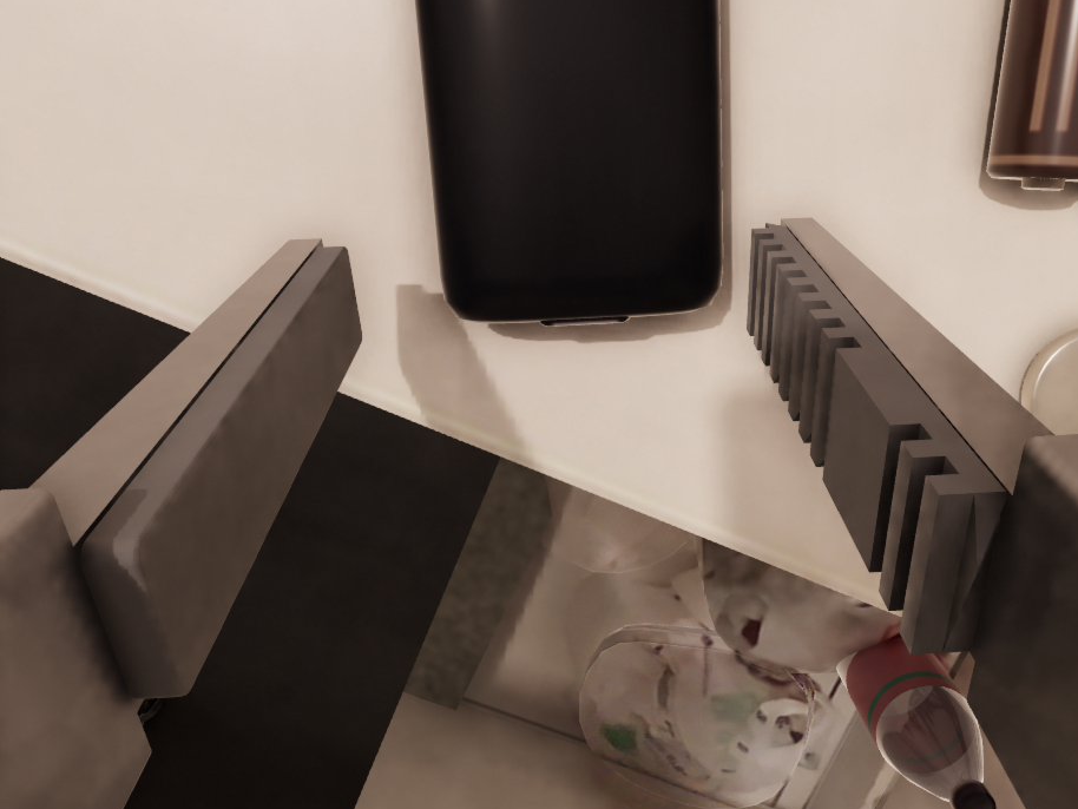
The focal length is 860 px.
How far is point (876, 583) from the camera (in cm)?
13.5
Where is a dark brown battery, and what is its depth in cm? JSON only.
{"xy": [1077, 72], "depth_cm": 10.4}
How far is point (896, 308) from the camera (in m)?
0.073
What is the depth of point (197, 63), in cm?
11.4
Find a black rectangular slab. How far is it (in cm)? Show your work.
Location: (543, 165)
Opposite edges: (427, 133), (721, 129)
Size in the image = √((721 - 427)² + (133 - 129)²) = 294 px
True size ≈ 3.4 cm
Depth = focal length × true size / size in the image = 860 × 3.4 / 294 = 9.9 cm
